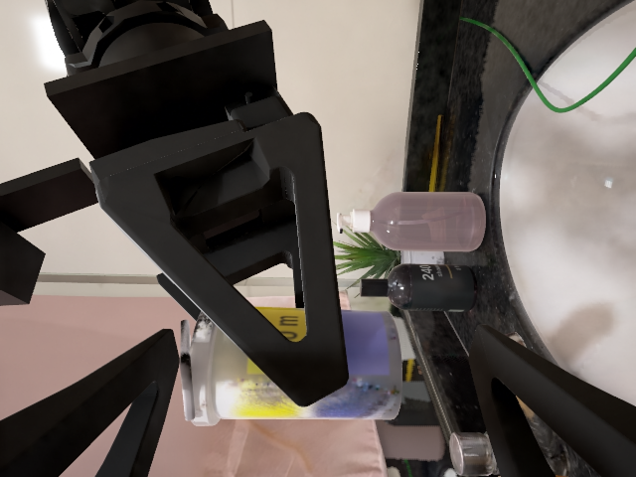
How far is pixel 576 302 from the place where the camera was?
1.216 feet

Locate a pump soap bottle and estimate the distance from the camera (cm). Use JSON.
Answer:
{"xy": [413, 212], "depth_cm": 44.0}

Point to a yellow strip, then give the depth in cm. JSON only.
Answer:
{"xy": [438, 137], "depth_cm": 59.5}

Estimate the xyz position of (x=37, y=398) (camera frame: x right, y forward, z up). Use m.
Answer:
(-0.307, 0.413, -0.176)

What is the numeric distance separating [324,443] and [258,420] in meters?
0.073

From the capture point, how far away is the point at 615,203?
1.270 feet

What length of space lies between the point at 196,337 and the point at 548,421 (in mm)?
84

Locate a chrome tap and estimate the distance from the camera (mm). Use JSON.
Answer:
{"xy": [470, 454], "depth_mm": 295}

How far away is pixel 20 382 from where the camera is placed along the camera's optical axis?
0.435 metres

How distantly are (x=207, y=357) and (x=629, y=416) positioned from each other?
0.090 m

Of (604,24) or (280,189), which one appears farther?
(604,24)

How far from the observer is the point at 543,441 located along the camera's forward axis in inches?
11.17

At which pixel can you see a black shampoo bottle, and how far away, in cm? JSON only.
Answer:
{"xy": [409, 295], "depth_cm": 45.7}

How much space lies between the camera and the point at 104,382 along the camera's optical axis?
7.9 centimetres

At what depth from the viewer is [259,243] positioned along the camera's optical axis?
157mm

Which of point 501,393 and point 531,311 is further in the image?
point 531,311

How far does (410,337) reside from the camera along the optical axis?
548 millimetres

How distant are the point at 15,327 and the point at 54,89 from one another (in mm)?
588

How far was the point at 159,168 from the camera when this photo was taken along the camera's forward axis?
0.104 metres

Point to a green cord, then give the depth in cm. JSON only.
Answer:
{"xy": [523, 67], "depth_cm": 36.0}

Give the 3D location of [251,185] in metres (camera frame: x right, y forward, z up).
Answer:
(-0.020, 0.114, 0.016)

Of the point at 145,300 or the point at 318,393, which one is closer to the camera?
the point at 318,393
